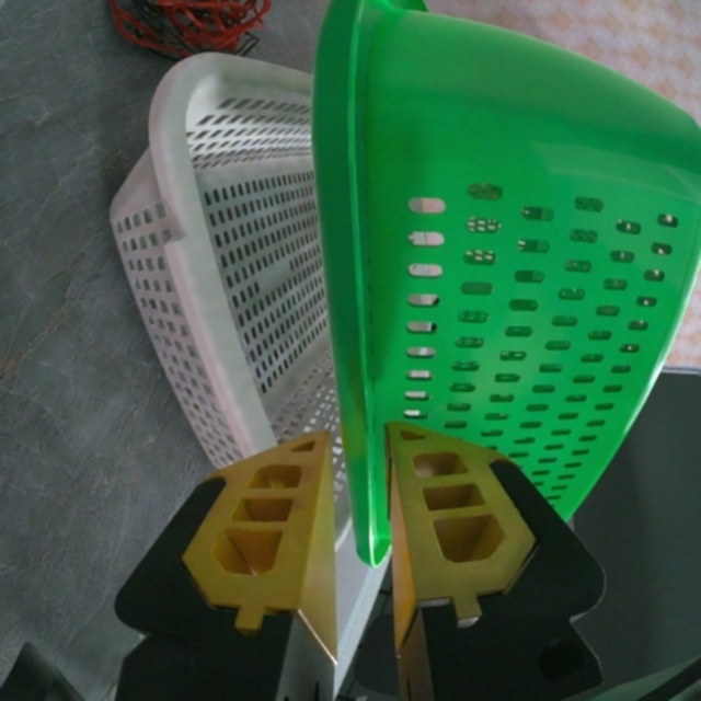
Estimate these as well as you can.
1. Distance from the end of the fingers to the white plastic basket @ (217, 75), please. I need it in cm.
12.5 centimeters
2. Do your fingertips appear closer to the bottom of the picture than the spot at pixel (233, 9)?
yes
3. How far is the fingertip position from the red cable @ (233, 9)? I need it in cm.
25.1 centimeters
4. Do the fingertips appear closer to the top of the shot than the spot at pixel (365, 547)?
yes
